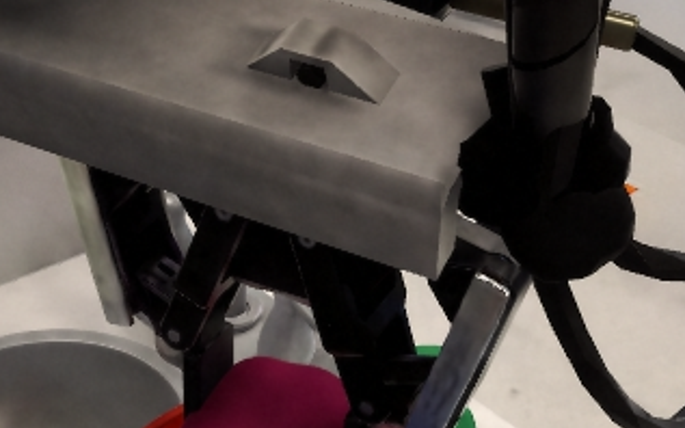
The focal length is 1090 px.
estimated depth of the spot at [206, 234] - 11.8 inches
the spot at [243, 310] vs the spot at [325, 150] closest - the spot at [325, 150]
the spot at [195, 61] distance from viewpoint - 7.2 inches
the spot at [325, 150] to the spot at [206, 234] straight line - 5.5 inches
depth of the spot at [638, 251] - 6.8 inches
